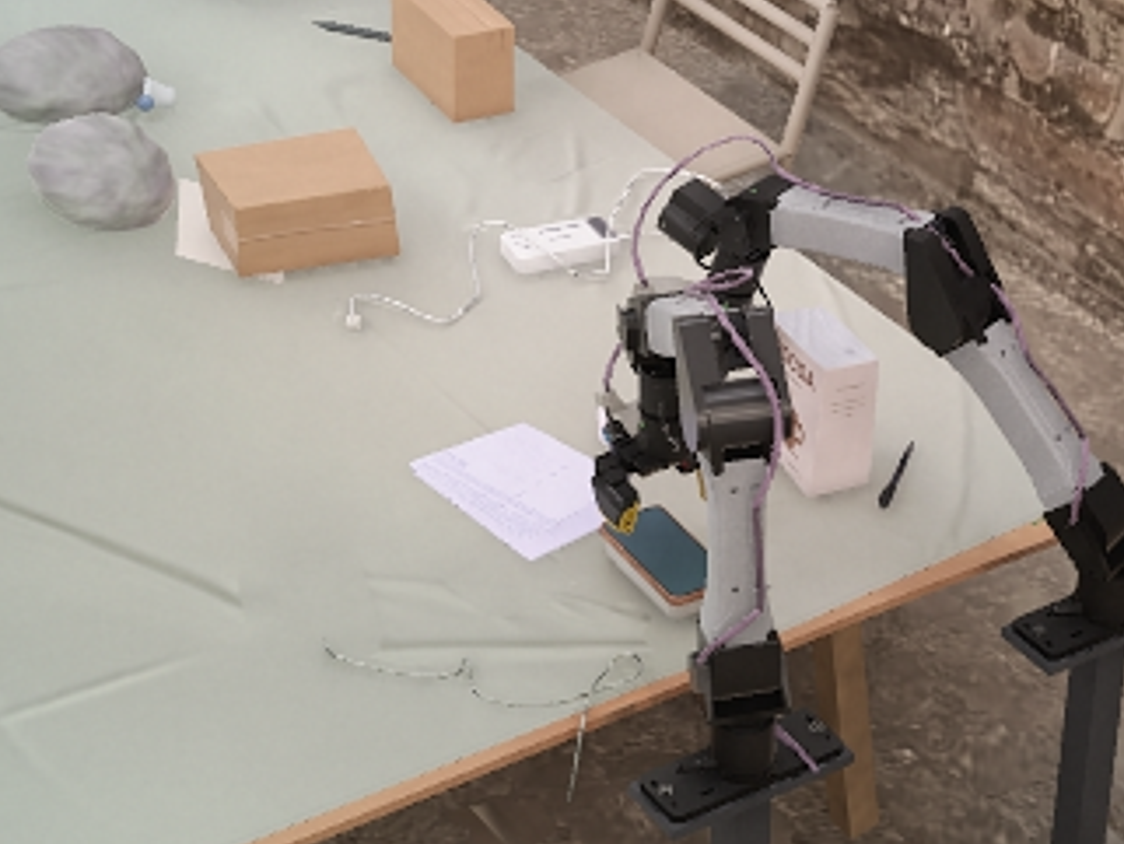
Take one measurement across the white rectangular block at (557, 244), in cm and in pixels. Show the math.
True size: about 15.3 cm
Edges: (501, 255), (616, 234)
Size in the image = sqrt((616 - 501)^2 + (255 - 234)^2) = 117 px
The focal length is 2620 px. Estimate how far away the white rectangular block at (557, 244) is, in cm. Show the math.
Distance = focal length * true size / size in the image = 2620 * 15.3 / 117 = 342.6 cm
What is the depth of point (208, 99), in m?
3.80
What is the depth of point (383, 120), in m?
3.75
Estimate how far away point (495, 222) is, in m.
3.44
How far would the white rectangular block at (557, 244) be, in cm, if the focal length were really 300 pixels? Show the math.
Distance = focal length * true size / size in the image = 300 * 15.3 / 117 = 39.2 cm
